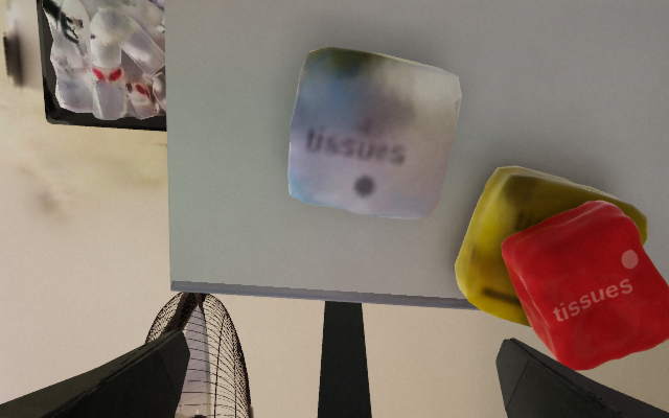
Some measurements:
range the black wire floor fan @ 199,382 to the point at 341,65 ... 60 cm
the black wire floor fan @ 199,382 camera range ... 77 cm
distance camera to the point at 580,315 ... 30 cm
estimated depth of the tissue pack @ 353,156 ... 34 cm
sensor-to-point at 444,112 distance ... 33 cm
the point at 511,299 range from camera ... 36 cm
